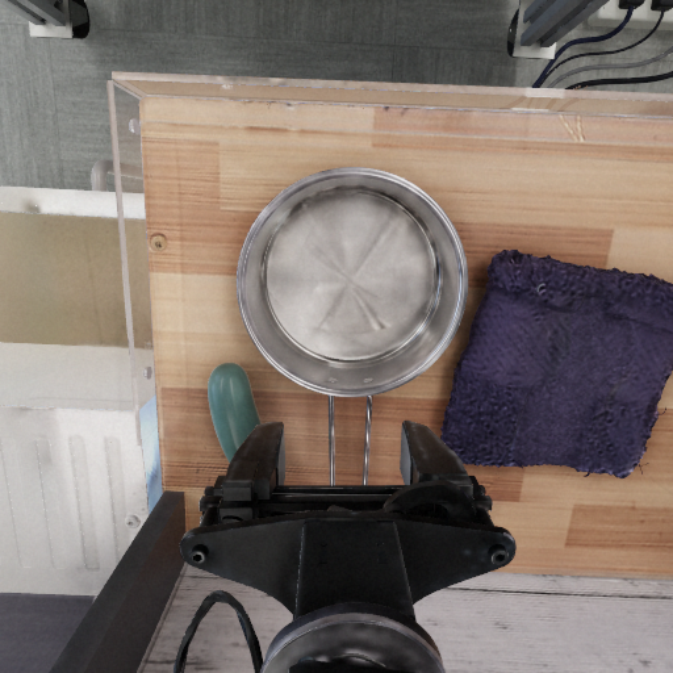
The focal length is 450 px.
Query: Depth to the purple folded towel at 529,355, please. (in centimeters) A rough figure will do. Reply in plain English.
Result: Measured from the camera, the purple folded towel at 529,355 is 22 centimeters away.
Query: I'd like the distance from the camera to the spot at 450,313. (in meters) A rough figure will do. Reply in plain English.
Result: Along the camera's viewing axis, the spot at 450,313 is 0.20 meters out.
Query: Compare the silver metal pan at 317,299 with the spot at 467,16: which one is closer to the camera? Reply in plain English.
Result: The nearer to the camera, of the silver metal pan at 317,299 and the spot at 467,16, is the silver metal pan at 317,299.
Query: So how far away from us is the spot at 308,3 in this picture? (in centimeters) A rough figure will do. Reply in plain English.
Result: In camera coordinates, the spot at 308,3 has a depth of 64 centimeters.
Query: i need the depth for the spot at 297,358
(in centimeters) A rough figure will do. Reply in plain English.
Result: The spot at 297,358 is at a depth of 22 centimeters.
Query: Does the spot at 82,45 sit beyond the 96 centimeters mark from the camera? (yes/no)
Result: no
